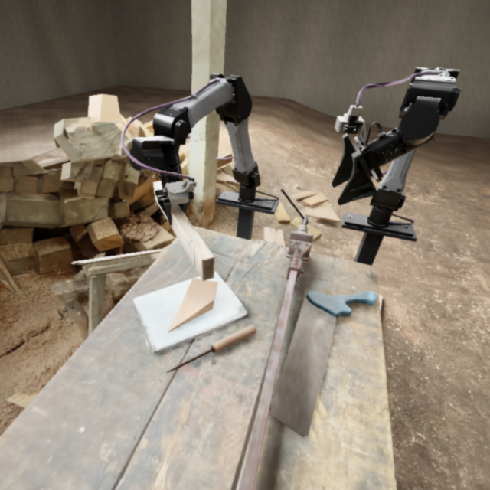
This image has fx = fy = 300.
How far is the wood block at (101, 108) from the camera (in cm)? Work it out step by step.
Actual size: about 10.6 cm
Edge pixels: (88, 108), (119, 108)
Size in pixels = 119 - 88 = 31 px
Distance = focal length * actual size / size in pixels = 300 * 10.6 / 31 = 102.6 cm
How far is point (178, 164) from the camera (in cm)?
77.0
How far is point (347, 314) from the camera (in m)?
0.715
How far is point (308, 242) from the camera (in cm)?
81.3
